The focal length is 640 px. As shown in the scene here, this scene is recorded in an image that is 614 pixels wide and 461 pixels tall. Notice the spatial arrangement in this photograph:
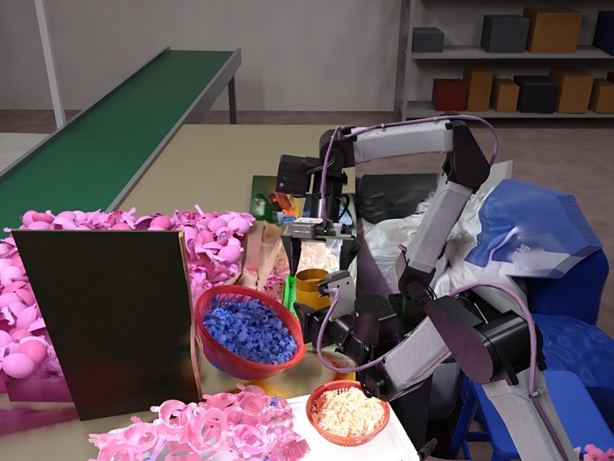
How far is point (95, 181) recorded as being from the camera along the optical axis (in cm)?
215.5

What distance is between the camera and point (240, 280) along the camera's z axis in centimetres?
147.3

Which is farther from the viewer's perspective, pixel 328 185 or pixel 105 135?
pixel 105 135

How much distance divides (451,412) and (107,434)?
4.341ft

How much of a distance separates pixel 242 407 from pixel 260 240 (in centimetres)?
66.2

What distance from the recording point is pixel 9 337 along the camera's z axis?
120.7 cm

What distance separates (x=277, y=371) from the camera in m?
1.190

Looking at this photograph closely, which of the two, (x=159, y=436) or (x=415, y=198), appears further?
(x=415, y=198)

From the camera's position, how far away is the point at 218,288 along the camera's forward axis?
1281 mm

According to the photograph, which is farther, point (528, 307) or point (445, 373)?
point (528, 307)

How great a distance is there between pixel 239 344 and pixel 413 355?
409 millimetres

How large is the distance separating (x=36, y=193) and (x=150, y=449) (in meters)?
1.323

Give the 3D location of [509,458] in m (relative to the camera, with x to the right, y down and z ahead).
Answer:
(0.444, 0.501, 1.400)

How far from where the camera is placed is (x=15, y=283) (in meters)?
1.365

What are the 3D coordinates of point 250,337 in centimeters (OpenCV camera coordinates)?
(-10.9, 20.6, 123.6)

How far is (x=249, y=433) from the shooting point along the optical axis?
0.964 meters

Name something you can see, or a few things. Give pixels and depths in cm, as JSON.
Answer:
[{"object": "large red basket", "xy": [286, 316], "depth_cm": 131.9}, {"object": "small red basket", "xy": [309, 403], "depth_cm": 108.1}]

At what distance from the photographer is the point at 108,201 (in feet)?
6.604
